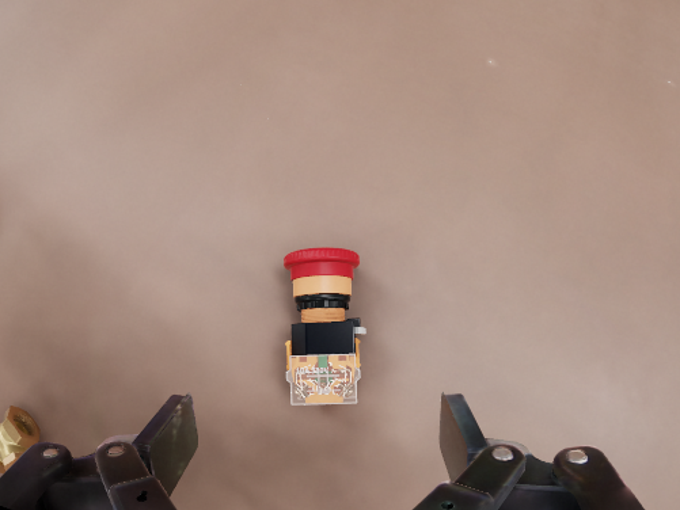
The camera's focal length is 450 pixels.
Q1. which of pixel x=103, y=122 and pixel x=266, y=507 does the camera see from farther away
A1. Pixel x=103, y=122.

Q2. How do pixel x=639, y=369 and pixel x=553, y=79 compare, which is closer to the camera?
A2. Pixel x=639, y=369.

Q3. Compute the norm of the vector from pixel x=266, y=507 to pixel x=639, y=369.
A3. About 229 millimeters.

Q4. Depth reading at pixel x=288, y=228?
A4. About 259 millimeters.

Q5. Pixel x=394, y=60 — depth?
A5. About 295 millimeters.

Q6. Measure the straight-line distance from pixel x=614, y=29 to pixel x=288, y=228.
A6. About 329 millimeters.

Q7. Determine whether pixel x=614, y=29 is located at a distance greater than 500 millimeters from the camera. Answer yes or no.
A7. No.

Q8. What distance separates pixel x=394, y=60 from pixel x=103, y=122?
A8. About 219 millimeters.

